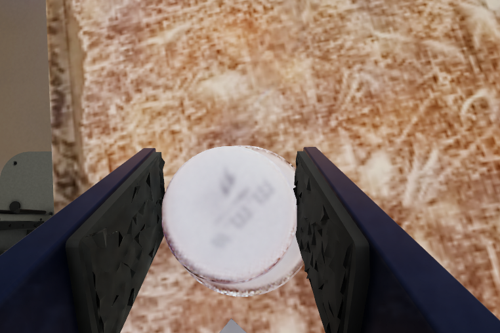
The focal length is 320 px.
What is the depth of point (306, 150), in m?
0.090
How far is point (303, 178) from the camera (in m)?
0.081
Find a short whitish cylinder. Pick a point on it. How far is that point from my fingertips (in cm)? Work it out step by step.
Where the fingertips would meet: pixel (229, 190), depth ≈ 9.7 cm
Short whitish cylinder: pixel (211, 227), depth ≈ 9.1 cm
Forward = object depth - fingertip depth = 9.1 - 9.7 = -0.6 cm
Right of the fingertips ≈ -0.5 cm
Down from the fingertips ≈ 1.0 cm
Straight-line distance = √(forward² + right² + down²) = √((-0.6)² + (-0.5)² + 1.0²) = 1.3 cm
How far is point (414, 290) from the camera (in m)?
0.034
